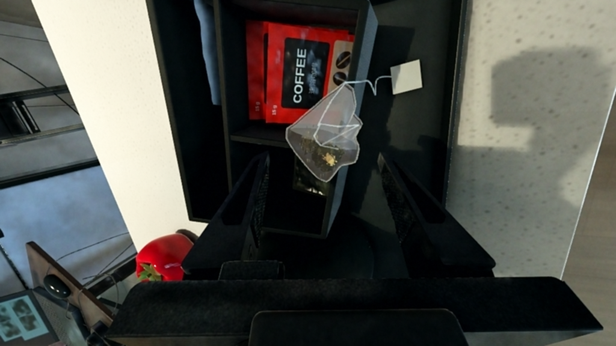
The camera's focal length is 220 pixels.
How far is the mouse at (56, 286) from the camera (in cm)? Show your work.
True span ≈ 10.7 cm
Opposite edges: (45, 276), (67, 297)
Span in pixels = sqrt((67 - 45)^2 + (297 - 276)^2) = 30 px
Distance = focal length * true span / span in pixels = 220 * 10.7 / 30 = 78.5 cm
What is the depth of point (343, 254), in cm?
18.4
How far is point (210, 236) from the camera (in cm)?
7.3
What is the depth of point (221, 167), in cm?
20.0
